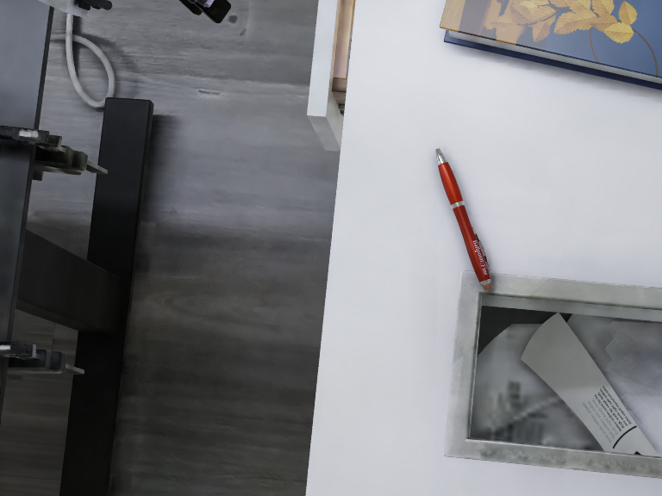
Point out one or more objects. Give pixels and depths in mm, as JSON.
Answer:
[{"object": "power cord", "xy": [69, 47], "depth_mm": 2310}, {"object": "red pen", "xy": [452, 183], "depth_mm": 1344}]

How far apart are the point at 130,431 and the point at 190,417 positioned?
9.3 centimetres

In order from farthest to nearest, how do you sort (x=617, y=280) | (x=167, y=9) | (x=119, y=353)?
1. (x=167, y=9)
2. (x=119, y=353)
3. (x=617, y=280)

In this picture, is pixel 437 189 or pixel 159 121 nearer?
pixel 437 189

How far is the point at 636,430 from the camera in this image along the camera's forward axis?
144.1cm

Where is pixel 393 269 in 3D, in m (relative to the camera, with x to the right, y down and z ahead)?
(0.056, 0.020, 1.351)

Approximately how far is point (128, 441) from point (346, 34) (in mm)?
964

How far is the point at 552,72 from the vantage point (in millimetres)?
1363

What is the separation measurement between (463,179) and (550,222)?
0.284ft

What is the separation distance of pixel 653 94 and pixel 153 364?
1.096m

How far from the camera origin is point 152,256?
2270mm

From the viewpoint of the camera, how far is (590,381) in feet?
4.801

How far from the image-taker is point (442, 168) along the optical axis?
134.8 cm

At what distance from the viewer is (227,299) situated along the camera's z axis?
2.249 m

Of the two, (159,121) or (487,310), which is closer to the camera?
(487,310)

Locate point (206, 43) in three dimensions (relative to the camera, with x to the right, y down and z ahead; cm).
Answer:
(-19.0, -31.3, 231.1)

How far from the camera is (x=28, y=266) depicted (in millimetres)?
1752

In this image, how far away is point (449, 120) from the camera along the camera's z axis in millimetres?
1366
